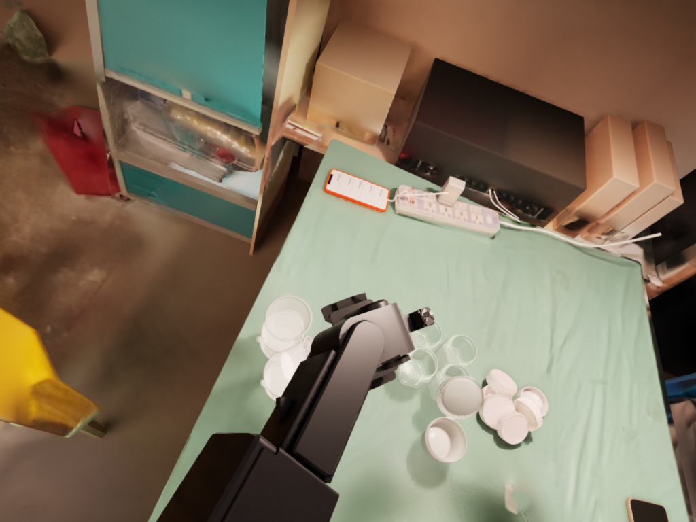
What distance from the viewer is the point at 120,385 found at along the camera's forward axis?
117.3 cm

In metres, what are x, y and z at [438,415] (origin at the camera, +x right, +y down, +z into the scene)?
(0.164, 0.281, 0.753)

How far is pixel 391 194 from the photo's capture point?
0.993 meters

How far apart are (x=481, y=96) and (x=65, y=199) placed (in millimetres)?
1371

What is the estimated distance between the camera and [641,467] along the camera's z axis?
0.790 meters

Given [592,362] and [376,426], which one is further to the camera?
[592,362]

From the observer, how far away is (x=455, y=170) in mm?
1041

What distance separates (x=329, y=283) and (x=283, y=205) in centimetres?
83.6

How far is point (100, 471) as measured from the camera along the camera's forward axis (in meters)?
1.065

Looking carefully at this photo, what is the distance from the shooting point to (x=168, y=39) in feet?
2.791

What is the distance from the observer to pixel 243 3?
744 millimetres

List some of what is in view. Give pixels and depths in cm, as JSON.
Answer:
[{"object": "phone", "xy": [359, 193], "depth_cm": 96.2}, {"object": "white power strip", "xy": [457, 217], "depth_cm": 96.2}, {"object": "screw cap", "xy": [489, 416], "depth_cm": 75.2}, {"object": "cup", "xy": [295, 318], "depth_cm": 64.7}]

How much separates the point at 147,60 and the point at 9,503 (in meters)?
1.093

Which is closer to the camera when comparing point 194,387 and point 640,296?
point 640,296

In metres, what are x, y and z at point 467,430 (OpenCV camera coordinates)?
(0.216, 0.307, 0.751)

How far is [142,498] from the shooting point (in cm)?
105.6

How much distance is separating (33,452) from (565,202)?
58.27 inches

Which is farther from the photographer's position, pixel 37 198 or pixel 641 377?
pixel 37 198
